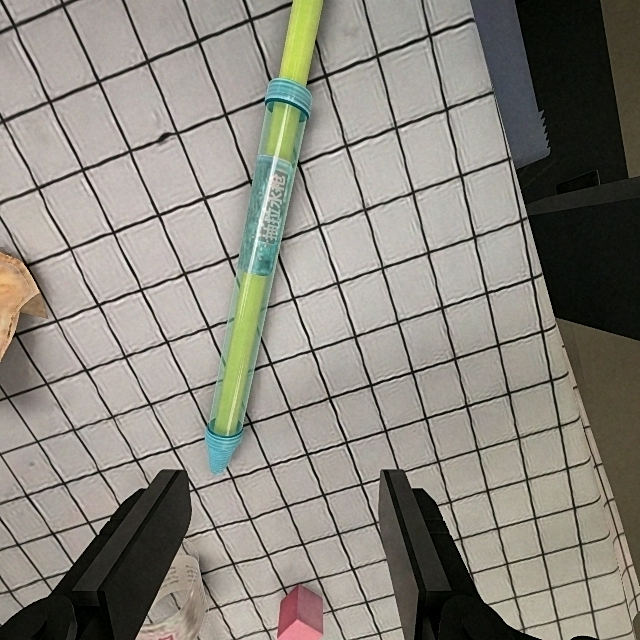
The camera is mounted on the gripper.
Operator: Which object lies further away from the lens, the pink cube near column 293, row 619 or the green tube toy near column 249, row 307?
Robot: pink cube
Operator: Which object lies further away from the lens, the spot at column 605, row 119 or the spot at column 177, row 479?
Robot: spot at column 605, row 119
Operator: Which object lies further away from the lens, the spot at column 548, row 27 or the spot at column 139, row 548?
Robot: spot at column 548, row 27
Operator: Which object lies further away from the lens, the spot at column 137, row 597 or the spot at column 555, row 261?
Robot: spot at column 555, row 261
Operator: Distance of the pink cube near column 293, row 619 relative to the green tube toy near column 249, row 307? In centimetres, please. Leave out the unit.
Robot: 30.3
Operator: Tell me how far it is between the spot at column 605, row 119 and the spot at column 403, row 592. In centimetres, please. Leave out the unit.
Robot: 107.4
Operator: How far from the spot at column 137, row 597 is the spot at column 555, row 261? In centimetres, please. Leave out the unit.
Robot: 47.2
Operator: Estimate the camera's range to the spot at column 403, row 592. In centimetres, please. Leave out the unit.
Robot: 7.1
